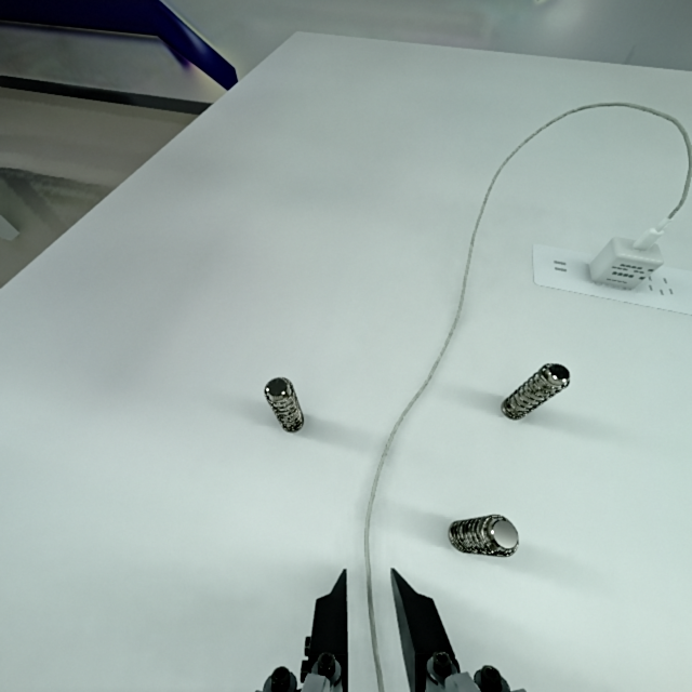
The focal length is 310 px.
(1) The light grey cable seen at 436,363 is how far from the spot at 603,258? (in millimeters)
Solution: 182 mm
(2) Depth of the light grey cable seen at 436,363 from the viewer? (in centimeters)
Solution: 23.6 cm
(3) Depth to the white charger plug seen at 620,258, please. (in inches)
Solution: 10.1 in
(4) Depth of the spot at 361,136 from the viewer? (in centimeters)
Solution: 42.5 cm
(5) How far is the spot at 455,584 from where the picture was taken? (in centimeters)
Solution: 16.9 cm
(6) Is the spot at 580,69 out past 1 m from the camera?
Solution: No
